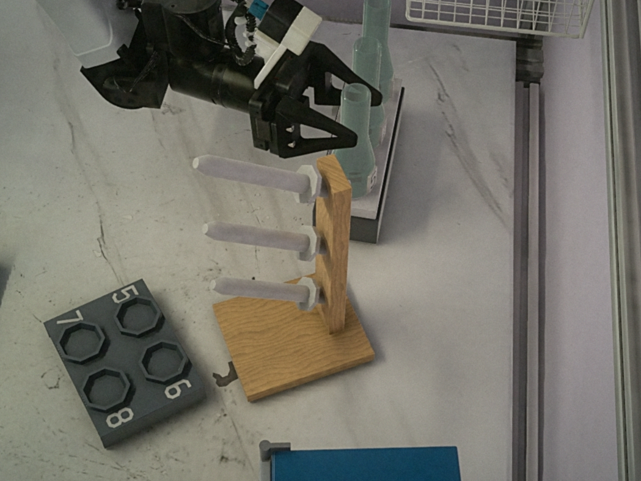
range to the surface at <142, 26> (m) = 0.983
depth excess of the surface at <171, 204> over the surface at <215, 221> (m) = 0.277
the draining rack at <263, 327> range from camera (m) = 0.965
spatial distance the dark grey carrier at <124, 332> to the draining rack at <263, 327> (m) = 0.133
the dark grey carrier at <124, 332> depth estimate (m) = 0.941
measured depth of the surface at <457, 211> (m) = 1.072
